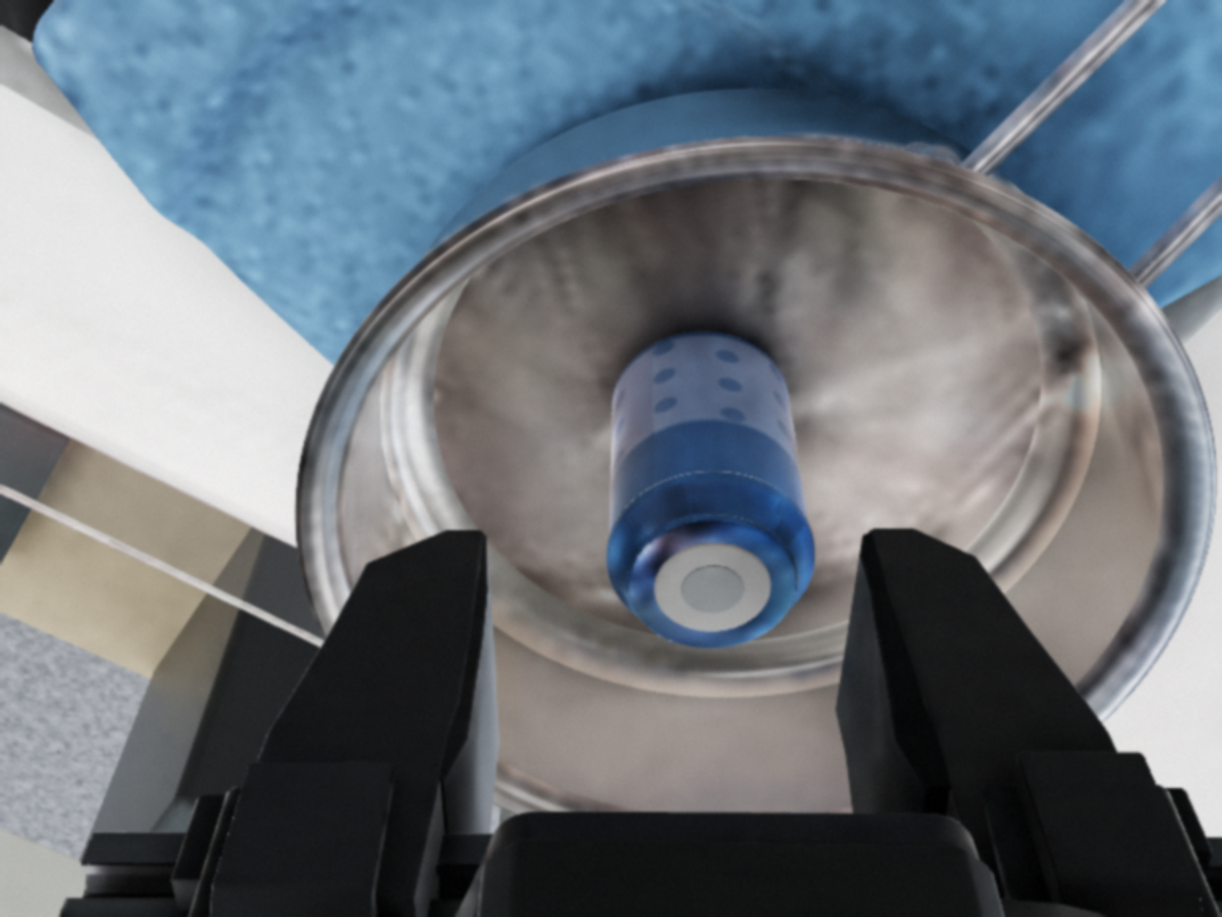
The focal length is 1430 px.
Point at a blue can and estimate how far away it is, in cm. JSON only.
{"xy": [708, 409], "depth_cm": 15.5}
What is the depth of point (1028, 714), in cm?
12.0
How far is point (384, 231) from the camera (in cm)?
17.0
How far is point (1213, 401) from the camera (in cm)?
19.0
